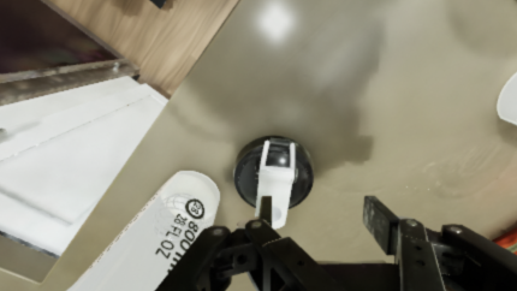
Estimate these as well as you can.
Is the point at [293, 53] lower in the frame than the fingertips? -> no
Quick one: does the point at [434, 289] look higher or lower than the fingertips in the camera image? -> lower
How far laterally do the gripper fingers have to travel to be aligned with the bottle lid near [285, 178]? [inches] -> left 0.8 inches
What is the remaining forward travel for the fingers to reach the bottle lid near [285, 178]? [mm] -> 58 millimetres
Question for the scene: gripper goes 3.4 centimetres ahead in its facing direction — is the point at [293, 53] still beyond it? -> yes
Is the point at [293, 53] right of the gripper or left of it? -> left
